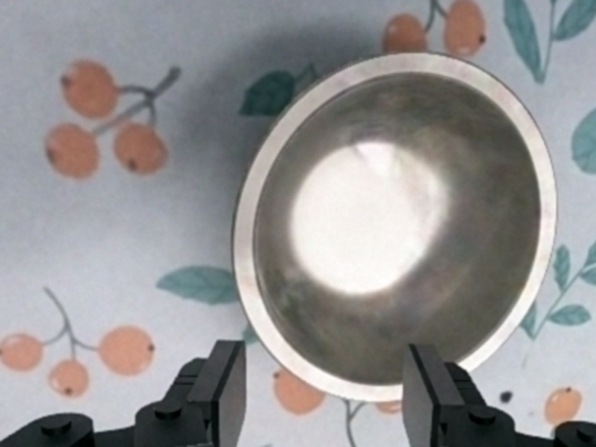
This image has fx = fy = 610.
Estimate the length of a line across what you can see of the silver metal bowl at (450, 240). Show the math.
True size ~ 13.5 cm
Edge pixels: (394, 50), (394, 401)
Size in the image = 401 - 50 = 351 px
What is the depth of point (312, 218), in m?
0.262
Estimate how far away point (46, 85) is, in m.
0.216
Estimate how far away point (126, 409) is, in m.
0.258
